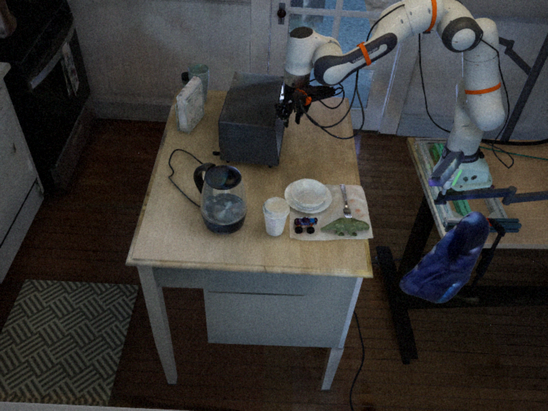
From where the picture was taken, the white cup at pixel (275, 228) is about 171cm away.
The image puts the toy truck at pixel (302, 221) at a depth of 173cm.
Between the glass electric kettle at pixel (230, 201) and the white bowl at pixel (312, 190), the one closer to the camera is the glass electric kettle.
Measured point to point, the toy truck at pixel (302, 221) and the white bowl at pixel (312, 190) are 20cm apart.
In this image, the depth of the green toy animal at pixel (352, 223) is roughly 172cm.
Between the toaster oven at pixel (243, 133) and pixel (113, 309), the more distant from the lens is pixel (113, 309).
